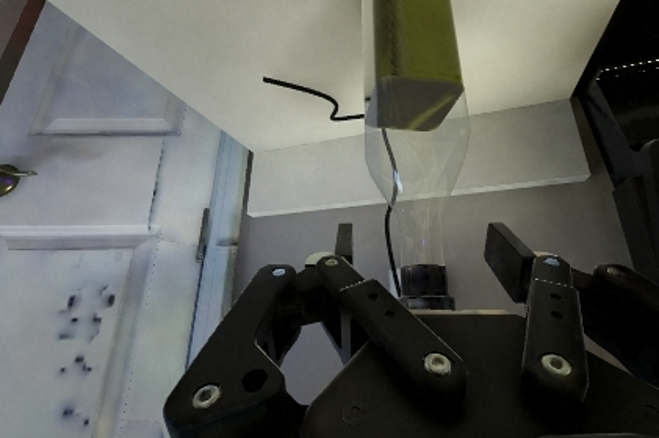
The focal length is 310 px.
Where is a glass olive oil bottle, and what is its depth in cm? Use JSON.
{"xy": [412, 83], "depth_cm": 18.3}
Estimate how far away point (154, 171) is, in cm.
58.5
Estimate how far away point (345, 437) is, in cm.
6.0
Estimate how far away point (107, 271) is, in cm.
52.6
